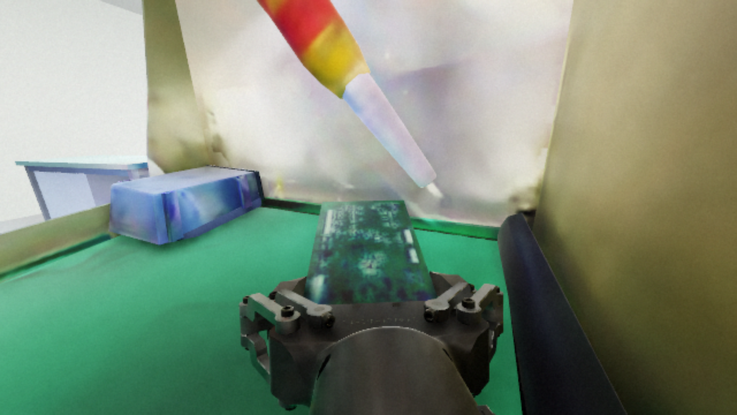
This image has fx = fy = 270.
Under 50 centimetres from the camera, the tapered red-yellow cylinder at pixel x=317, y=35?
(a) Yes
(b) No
a
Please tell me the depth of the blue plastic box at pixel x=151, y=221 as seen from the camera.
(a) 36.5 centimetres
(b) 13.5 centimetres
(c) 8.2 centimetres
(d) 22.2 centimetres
a
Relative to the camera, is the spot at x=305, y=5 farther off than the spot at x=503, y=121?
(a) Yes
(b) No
b
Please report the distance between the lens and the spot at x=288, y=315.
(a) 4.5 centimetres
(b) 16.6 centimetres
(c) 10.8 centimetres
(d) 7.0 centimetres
c
